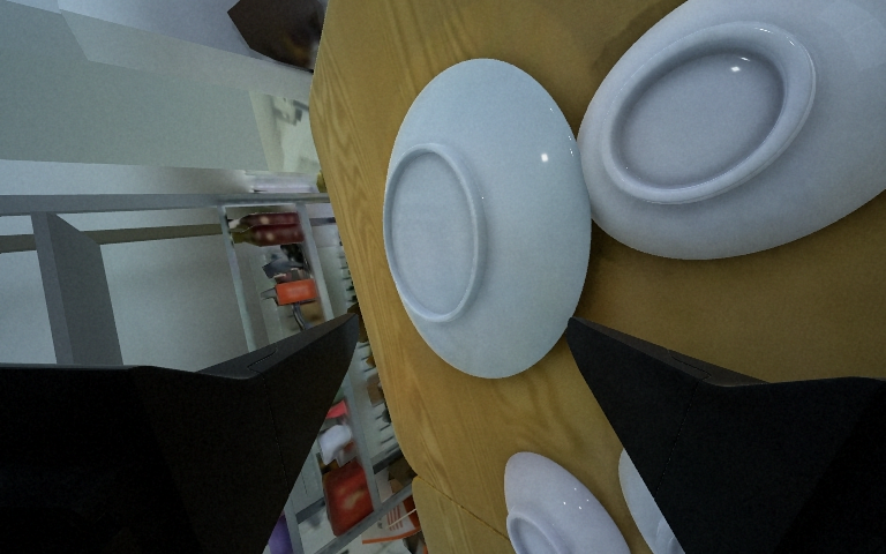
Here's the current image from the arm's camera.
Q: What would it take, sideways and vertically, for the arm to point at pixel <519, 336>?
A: Right 3.8 centimetres and down 3.0 centimetres
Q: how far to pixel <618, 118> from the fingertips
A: 9.8 centimetres
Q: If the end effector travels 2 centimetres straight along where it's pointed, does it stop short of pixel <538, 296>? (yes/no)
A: Yes
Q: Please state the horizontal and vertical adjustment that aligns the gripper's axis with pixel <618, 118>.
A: Right 5.6 centimetres and up 7.9 centimetres
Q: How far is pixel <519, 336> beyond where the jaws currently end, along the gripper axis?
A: 4.4 centimetres
